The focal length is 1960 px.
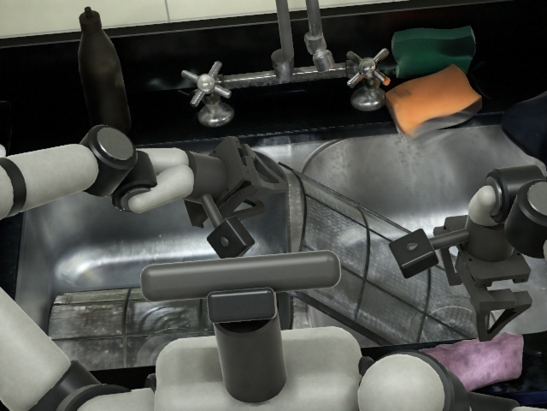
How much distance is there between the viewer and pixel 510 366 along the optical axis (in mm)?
2218

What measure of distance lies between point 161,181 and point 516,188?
0.44 metres

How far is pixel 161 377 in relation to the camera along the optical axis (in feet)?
6.11

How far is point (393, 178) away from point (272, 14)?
10.79 inches

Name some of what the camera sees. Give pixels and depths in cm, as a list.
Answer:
- dark brown bottle (100, 101): 255.2 cm
- grey tap spout (318, 47): 231.7 cm
- chrome cross tap handle (202, 83): 250.5 cm
- orange sponge (419, 97): 257.2 cm

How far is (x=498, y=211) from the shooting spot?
2031mm

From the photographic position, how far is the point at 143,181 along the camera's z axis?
2.23 m

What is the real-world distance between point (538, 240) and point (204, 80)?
66.4cm

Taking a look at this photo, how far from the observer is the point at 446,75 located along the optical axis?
8.520 feet

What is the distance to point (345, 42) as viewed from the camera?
8.587ft

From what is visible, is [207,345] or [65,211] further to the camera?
[65,211]

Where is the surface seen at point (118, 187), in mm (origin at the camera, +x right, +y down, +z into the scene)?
(-177, -20, 2234)

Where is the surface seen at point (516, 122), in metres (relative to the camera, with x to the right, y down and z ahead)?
(0.316, -0.108, 2.550)

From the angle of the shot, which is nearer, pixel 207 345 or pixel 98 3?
pixel 207 345

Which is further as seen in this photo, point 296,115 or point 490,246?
point 296,115

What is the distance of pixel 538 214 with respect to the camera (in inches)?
77.41

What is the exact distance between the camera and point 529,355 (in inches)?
88.66

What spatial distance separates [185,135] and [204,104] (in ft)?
0.18
